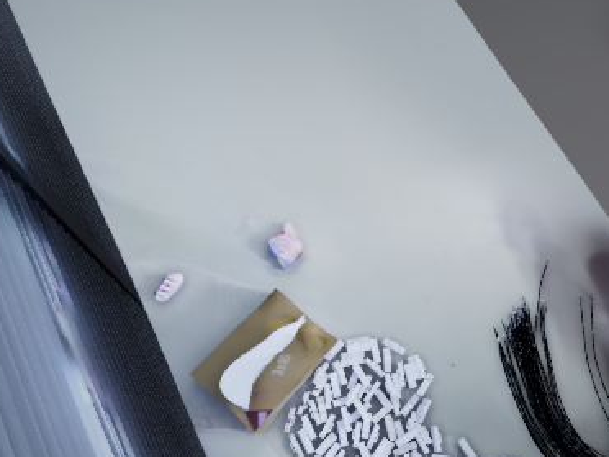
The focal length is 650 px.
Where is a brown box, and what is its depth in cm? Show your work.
Location: (248, 362)
Endpoints: (225, 404), (306, 315)
Apparent size = sqrt((306 - 225)^2 + (404 - 315)^2) = 120 px
Real size: about 12.8 cm
Depth = focal length * real size / apparent size = 650 * 12.8 / 120 = 69.3 cm
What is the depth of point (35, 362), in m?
0.582
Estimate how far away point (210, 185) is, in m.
0.853
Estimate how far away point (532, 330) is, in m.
0.822
